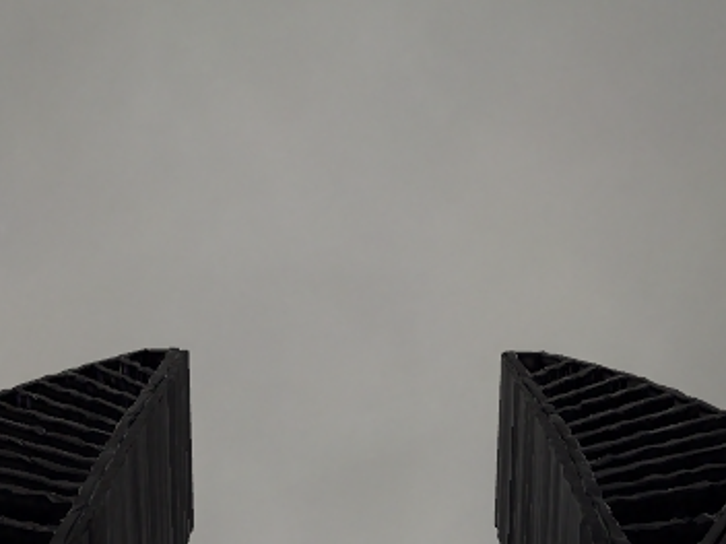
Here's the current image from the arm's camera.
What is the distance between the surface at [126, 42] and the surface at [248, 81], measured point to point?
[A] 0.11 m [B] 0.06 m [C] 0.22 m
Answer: B
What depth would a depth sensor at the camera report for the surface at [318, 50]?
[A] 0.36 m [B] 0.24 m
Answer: A
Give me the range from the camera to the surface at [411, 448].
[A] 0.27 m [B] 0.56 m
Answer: A
